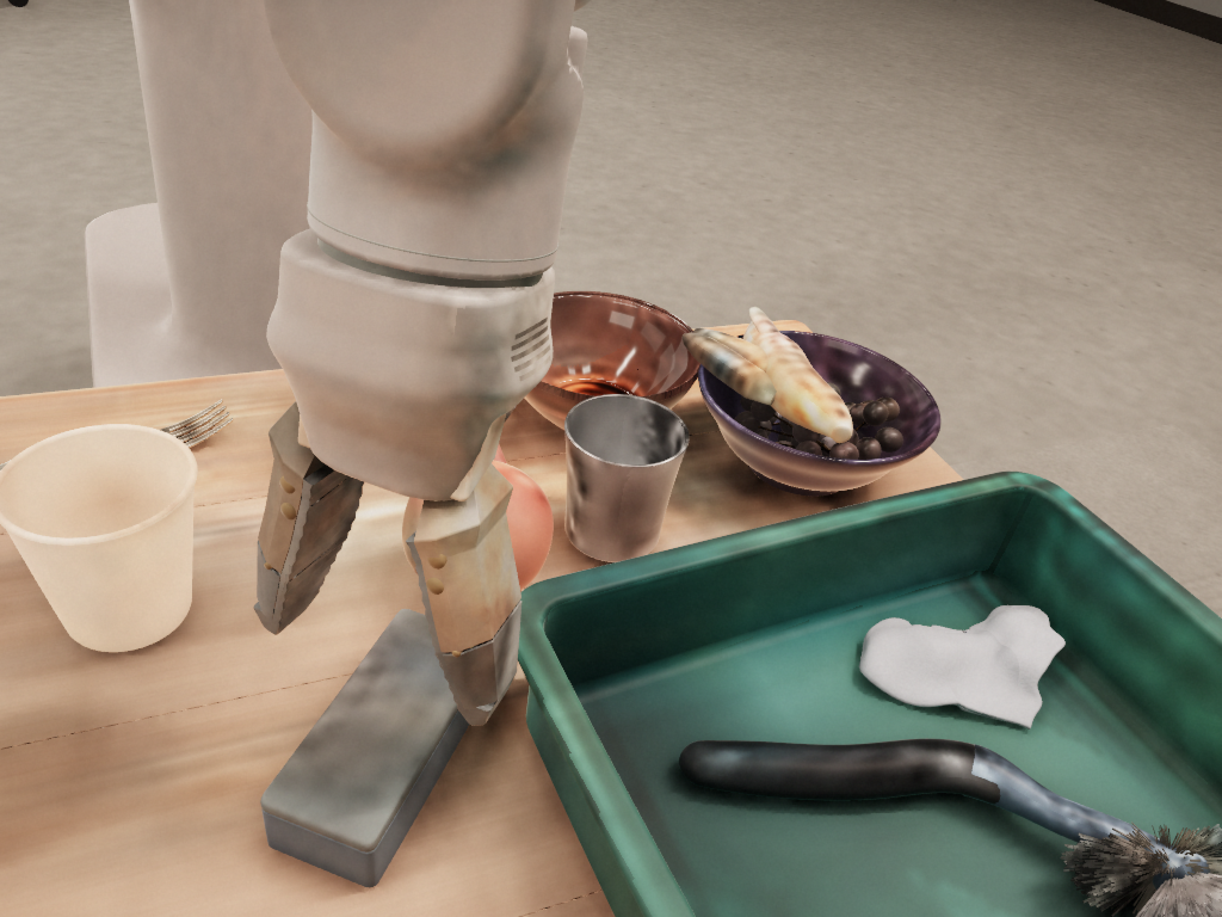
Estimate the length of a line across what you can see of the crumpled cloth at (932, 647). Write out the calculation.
True span ≈ 9.4 cm
Opposite edges: (866, 634), (1045, 670)
Span in pixels = sqrt((1045 - 866)^2 + (670 - 634)^2) = 183 px
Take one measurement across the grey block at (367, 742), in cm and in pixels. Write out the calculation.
True span ≈ 6.1 cm
Opposite edges: (321, 715), (436, 783)
Span in pixels = sqrt((436 - 321)^2 + (783 - 715)^2) = 134 px
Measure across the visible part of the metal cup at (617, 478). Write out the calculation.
True span ≈ 6.4 cm
Opposite edges: (567, 478), (675, 478)
Span in pixels = 675 - 567 = 108 px
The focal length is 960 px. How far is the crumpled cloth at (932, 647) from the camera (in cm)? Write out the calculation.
Depth = focal length * true span / span in pixels = 960 * 9.4 / 183 = 49.3 cm
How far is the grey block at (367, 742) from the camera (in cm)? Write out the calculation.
Depth = focal length * true span / span in pixels = 960 * 6.1 / 134 = 43.7 cm
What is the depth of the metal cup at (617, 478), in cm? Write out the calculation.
Depth = focal length * true span / span in pixels = 960 * 6.4 / 108 = 56.9 cm
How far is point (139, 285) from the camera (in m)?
1.10
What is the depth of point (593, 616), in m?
0.46
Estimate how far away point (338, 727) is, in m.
0.43
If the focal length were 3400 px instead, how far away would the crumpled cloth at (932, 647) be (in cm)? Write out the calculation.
Depth = focal length * true span / span in pixels = 3400 * 9.4 / 183 = 174.6 cm
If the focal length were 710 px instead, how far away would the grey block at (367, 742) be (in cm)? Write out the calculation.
Depth = focal length * true span / span in pixels = 710 * 6.1 / 134 = 32.3 cm
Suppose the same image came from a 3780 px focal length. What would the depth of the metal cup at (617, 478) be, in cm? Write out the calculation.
Depth = focal length * true span / span in pixels = 3780 * 6.4 / 108 = 224.0 cm
